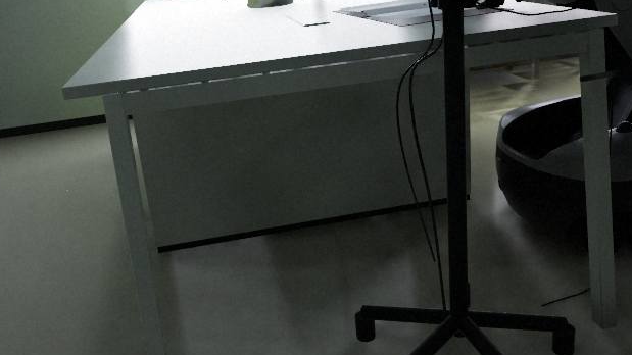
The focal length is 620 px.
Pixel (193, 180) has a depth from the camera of 7 feet.
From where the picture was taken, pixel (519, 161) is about 6 feet away.
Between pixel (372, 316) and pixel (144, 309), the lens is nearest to pixel (144, 309).
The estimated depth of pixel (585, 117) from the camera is 5 feet.
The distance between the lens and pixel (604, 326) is 5 feet.
